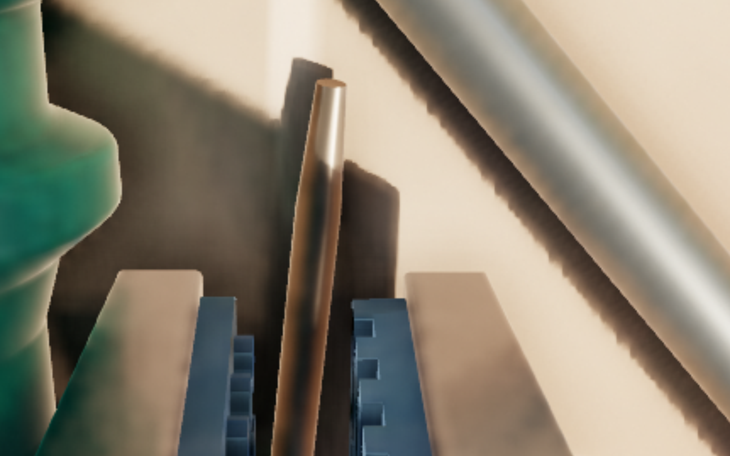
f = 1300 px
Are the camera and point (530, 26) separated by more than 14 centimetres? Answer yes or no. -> No.
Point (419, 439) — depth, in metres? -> Approximately 0.060 metres.
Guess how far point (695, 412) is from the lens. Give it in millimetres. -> Approximately 84 millimetres.
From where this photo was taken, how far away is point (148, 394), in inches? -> Approximately 2.4 inches.
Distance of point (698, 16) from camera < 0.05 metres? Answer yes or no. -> No.
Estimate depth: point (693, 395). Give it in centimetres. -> Approximately 8.3 centimetres.
